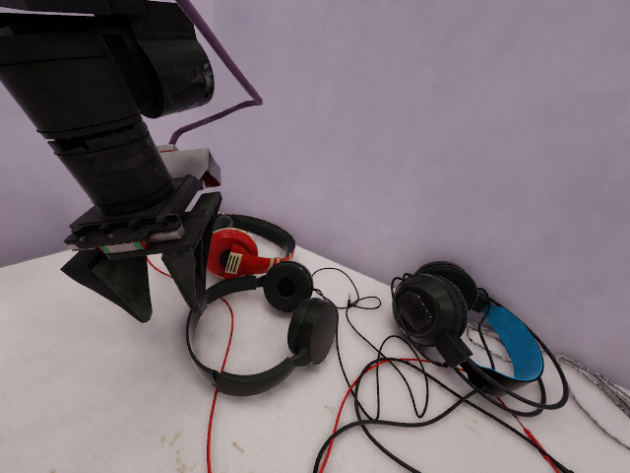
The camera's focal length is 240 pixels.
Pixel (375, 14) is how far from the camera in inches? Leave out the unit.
14

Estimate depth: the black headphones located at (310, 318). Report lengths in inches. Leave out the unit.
10

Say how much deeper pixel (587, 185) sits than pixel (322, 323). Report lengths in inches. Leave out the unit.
2

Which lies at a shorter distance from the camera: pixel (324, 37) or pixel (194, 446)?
pixel (194, 446)

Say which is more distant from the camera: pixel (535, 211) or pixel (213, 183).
pixel (535, 211)

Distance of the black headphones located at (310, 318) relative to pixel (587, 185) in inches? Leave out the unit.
16

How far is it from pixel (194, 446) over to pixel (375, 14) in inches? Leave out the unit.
22

